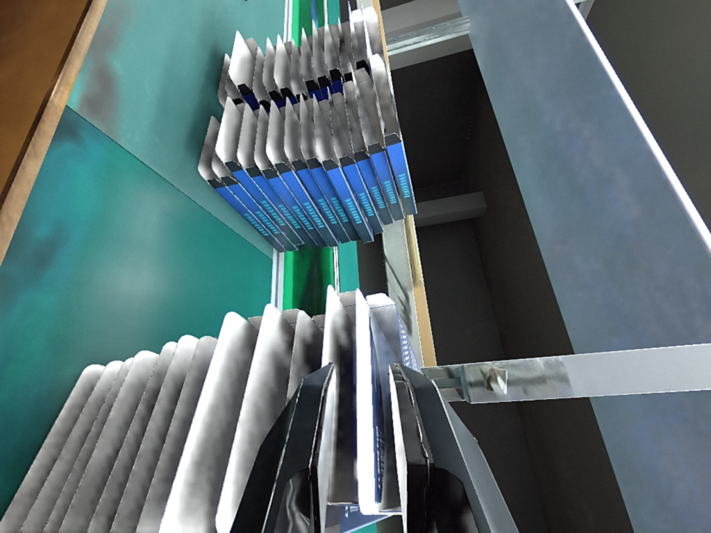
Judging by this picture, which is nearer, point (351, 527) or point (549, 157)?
point (351, 527)

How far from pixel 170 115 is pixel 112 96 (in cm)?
5.9

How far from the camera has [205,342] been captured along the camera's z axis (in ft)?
0.501

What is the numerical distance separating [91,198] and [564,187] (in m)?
0.743

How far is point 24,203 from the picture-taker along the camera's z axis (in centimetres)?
14.3

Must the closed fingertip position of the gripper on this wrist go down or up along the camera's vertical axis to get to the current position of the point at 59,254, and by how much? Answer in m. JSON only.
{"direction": "up", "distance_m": 0.047}

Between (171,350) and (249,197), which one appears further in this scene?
(249,197)

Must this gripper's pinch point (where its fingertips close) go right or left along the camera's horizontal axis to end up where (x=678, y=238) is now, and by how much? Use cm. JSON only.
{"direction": "right", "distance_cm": 40.4}

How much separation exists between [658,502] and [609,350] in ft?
0.771

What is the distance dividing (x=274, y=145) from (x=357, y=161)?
95 mm

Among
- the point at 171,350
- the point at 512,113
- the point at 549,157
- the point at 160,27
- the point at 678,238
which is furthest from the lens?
the point at 512,113

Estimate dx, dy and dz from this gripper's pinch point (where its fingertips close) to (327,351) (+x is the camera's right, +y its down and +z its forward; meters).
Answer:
(-0.016, 0.000, 0.023)

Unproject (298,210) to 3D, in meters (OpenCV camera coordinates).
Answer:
(-0.073, -0.072, 0.372)

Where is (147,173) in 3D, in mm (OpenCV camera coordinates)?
(-180, -81, 249)

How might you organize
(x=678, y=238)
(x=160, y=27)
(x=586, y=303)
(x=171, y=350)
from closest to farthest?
(x=171, y=350) < (x=160, y=27) < (x=678, y=238) < (x=586, y=303)

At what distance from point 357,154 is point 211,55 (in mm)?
256

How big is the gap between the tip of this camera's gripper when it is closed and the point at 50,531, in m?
0.163

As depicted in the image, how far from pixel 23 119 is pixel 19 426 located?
16.6cm

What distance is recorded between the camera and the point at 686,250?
0.354m

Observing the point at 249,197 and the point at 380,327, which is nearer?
the point at 380,327

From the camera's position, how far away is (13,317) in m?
0.154

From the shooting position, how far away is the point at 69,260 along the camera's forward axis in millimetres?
183

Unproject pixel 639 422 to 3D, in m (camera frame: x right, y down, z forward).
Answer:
(0.472, 0.259, 0.477)

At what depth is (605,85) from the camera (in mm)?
447

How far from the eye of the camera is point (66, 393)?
0.563ft

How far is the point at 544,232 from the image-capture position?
0.714 m

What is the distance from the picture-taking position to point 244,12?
47.7 centimetres
